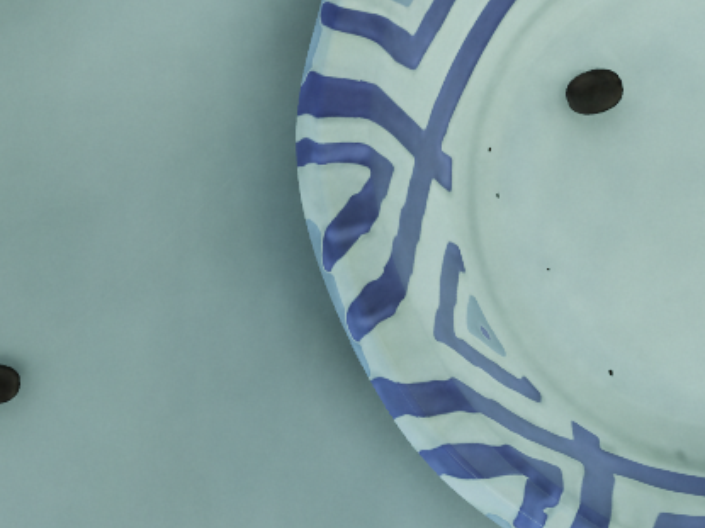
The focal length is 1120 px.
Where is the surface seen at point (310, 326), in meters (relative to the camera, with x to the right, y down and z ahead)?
(-0.007, 0.011, 0.196)

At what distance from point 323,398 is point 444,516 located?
0.096ft

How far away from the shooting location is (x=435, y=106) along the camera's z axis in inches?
7.43

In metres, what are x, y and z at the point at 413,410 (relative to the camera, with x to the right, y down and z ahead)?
(0.009, 0.021, 0.155)

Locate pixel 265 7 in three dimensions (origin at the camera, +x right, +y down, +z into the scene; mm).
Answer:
(-15, -46, 208)

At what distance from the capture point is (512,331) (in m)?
0.19

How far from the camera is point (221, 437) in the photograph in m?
0.19

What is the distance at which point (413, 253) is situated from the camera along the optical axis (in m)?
0.17

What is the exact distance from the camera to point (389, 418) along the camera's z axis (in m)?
0.19

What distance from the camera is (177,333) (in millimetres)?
196

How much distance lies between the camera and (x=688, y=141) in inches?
7.88

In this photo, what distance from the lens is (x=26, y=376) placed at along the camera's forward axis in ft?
0.64

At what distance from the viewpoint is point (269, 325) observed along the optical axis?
196mm
